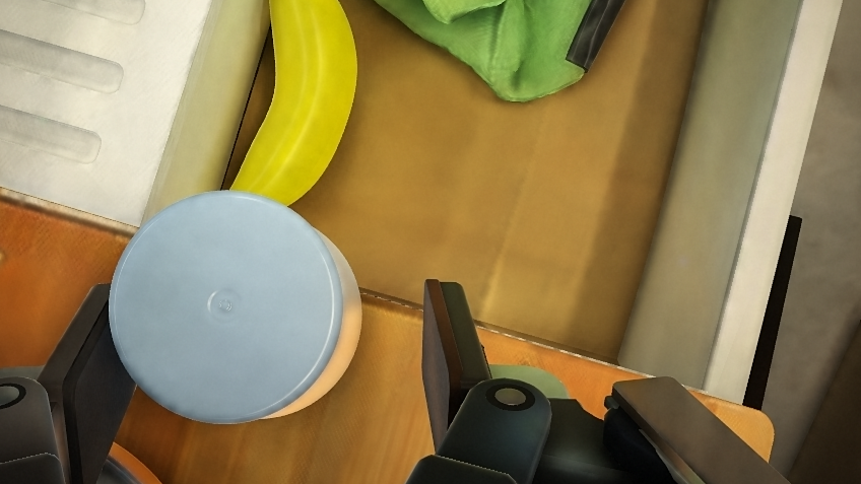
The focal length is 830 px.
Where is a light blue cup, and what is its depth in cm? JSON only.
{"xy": [218, 278], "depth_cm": 13.4}
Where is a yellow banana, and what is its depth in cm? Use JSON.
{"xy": [312, 85], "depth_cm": 27.7}
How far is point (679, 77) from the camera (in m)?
0.286
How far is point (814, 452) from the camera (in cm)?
73.8
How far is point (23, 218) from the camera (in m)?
0.201
